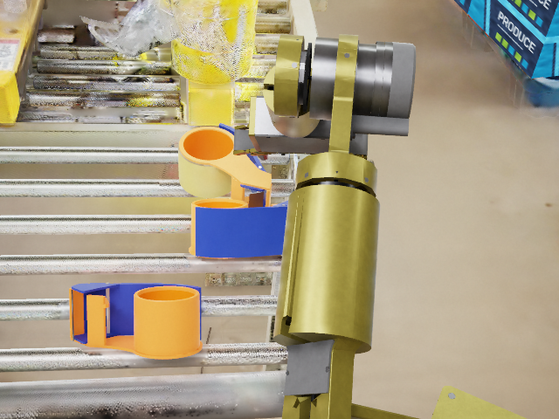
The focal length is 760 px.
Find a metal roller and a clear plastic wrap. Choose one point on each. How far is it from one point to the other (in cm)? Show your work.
Metal roller: pixel (89, 223), depth ≈ 97.8 cm
Clear plastic wrap: pixel (129, 37), depth ≈ 101.9 cm
Offset in the image plane ≈ 25.3 cm
Depth offset = 101.9 − 97.8 = 4.1 cm
Total distance = √(offset in the image plane² + depth offset²) = √(25.3² + 4.1²) = 25.6 cm
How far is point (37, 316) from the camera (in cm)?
87.3
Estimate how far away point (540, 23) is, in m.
2.23
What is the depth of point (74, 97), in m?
1.19
